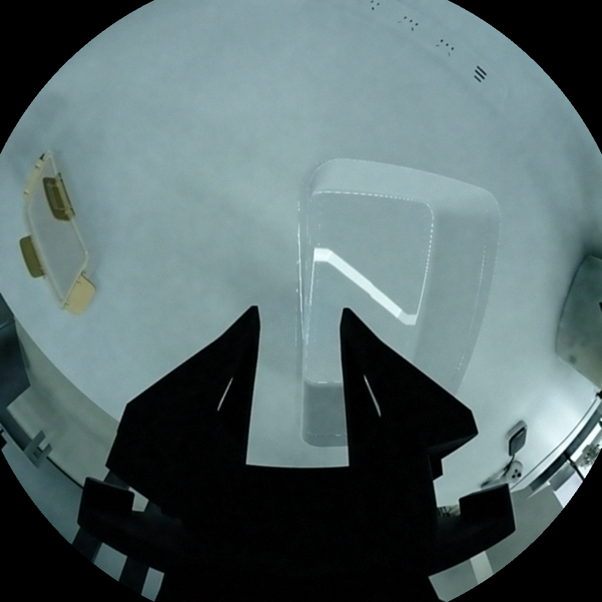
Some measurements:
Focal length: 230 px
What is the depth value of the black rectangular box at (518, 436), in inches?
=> Approximately 9.4 inches.
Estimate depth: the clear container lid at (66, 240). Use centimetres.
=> Depth: 13.8 centimetres.
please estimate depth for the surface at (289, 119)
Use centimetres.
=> Somewhere near 13.0 centimetres.
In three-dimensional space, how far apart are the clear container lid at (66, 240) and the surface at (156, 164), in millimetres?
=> Approximately 126 millimetres.
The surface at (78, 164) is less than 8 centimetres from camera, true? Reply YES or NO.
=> NO
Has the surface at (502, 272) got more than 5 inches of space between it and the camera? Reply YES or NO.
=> YES
